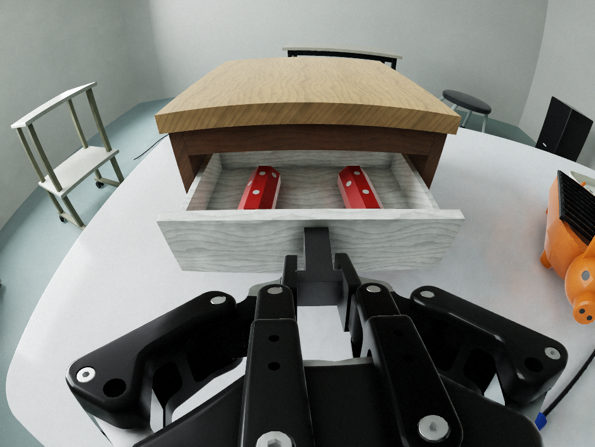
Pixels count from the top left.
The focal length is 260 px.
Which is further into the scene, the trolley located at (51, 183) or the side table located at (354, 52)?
side table

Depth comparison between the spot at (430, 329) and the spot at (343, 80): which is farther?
spot at (343, 80)

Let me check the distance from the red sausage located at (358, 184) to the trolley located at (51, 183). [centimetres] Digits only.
176.9

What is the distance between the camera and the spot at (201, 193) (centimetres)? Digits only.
17.7

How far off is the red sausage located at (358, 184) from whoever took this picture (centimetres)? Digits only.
17.0

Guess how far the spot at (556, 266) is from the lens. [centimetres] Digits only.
17.1

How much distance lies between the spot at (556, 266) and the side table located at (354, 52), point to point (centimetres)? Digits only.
173.7

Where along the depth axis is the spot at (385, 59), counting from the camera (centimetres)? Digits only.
147.8

